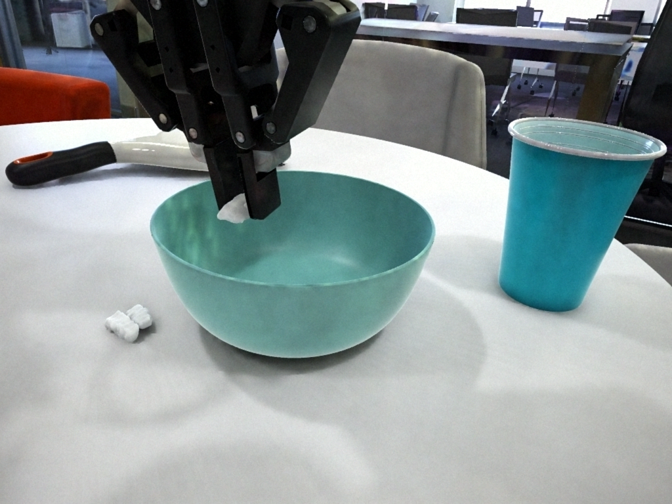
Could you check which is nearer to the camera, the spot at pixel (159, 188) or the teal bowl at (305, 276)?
The teal bowl at (305, 276).
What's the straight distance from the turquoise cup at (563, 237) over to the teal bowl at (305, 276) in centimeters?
Approx. 17.7 centimetres.
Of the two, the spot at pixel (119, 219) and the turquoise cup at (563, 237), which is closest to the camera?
The turquoise cup at (563, 237).
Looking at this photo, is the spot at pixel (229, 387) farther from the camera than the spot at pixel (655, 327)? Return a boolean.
False
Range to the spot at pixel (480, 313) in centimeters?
Approx. 33.8 centimetres.
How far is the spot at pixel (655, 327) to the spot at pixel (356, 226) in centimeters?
Approx. 21.8 centimetres.
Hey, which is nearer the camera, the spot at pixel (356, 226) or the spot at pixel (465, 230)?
The spot at pixel (356, 226).
